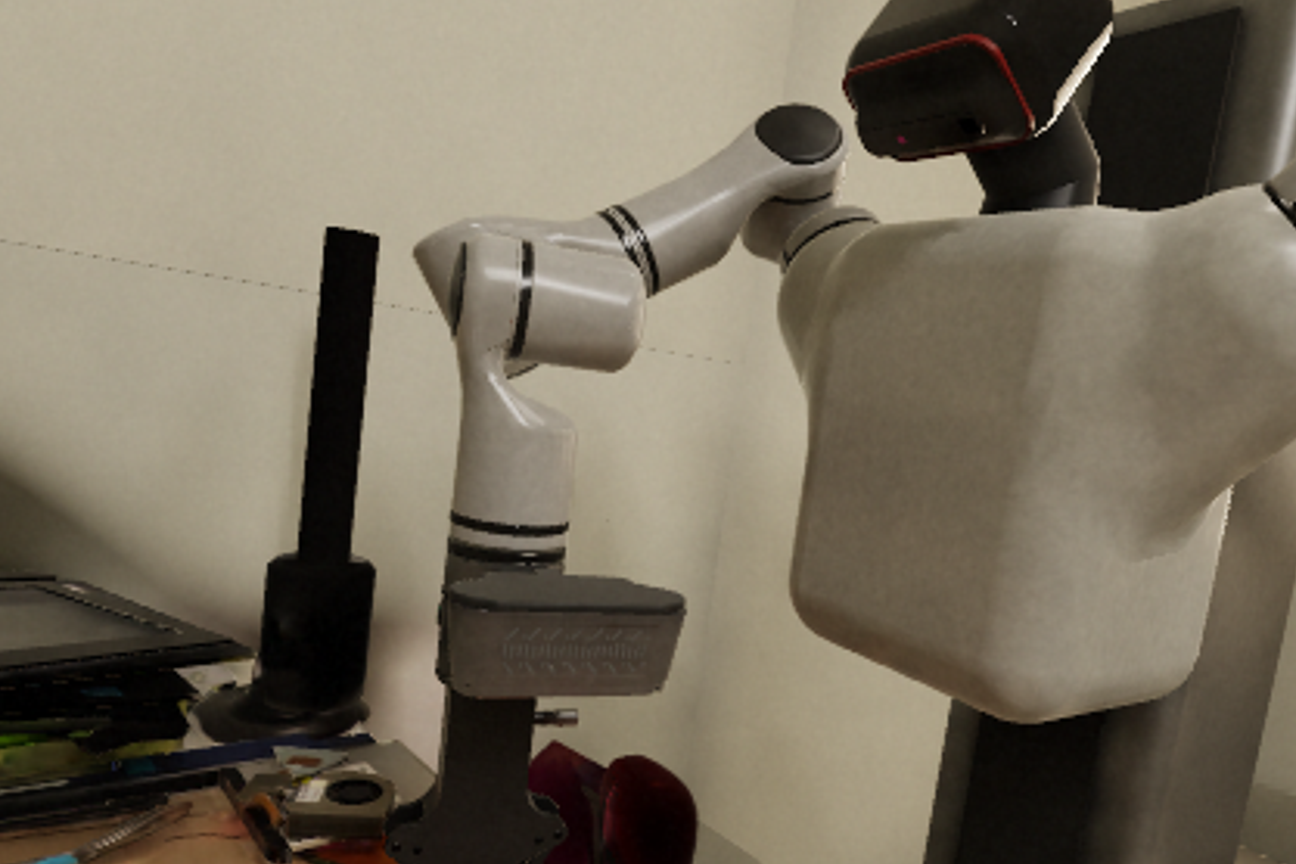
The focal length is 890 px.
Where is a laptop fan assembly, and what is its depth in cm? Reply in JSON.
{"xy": [337, 797], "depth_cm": 64.4}
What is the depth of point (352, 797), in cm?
63.7
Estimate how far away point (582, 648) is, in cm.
35.7
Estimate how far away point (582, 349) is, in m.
0.417
